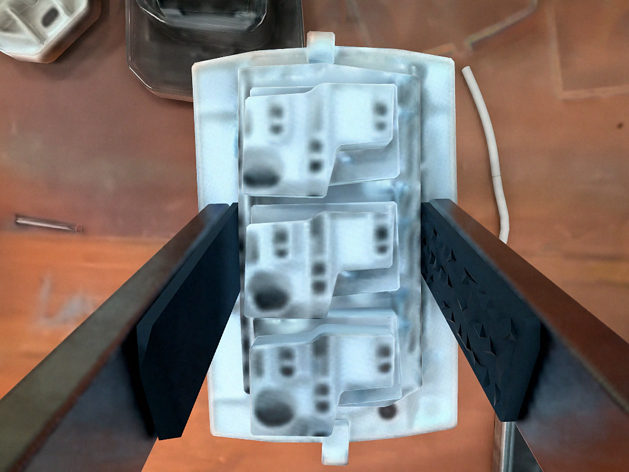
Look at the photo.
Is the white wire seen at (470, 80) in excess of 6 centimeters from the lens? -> yes
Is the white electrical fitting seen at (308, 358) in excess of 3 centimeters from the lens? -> yes
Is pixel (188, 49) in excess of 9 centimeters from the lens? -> yes
